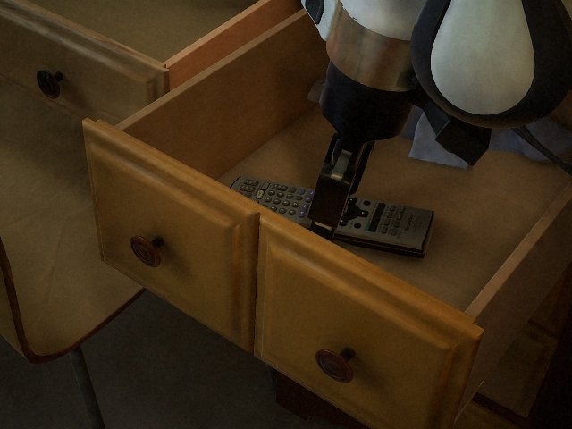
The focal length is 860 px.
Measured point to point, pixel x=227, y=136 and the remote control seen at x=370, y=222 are 168 mm apart.
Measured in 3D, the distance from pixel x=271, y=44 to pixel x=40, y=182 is 431 mm.
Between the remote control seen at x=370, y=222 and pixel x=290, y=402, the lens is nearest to the remote control seen at x=370, y=222.
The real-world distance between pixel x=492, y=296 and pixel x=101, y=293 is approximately 538 mm.
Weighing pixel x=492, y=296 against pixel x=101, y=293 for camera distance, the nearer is pixel x=492, y=296.
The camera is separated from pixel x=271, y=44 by 833 mm.
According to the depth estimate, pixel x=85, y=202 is 1091 mm from the camera.
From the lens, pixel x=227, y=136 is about 838 mm away.
